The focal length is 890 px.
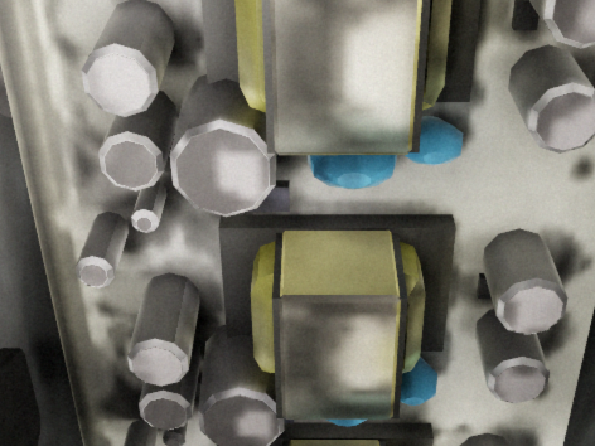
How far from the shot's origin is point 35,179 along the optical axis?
0.337 feet

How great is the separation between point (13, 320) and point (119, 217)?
0.089 feet

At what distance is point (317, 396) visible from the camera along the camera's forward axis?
0.321 ft

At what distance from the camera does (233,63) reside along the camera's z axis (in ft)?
0.301

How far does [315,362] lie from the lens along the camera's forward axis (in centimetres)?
9.5

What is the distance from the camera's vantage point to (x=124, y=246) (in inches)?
4.22

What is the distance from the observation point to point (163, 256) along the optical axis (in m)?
0.108

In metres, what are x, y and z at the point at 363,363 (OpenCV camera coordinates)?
(0.007, 0.015, 0.095)

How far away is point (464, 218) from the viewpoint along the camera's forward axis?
104 millimetres

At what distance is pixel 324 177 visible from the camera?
0.091 meters

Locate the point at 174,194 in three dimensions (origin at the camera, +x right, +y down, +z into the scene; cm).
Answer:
(-1.4, -0.3, 10.3)

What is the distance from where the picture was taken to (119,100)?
0.083 meters

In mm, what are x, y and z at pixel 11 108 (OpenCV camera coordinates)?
(-31, -12, 98)
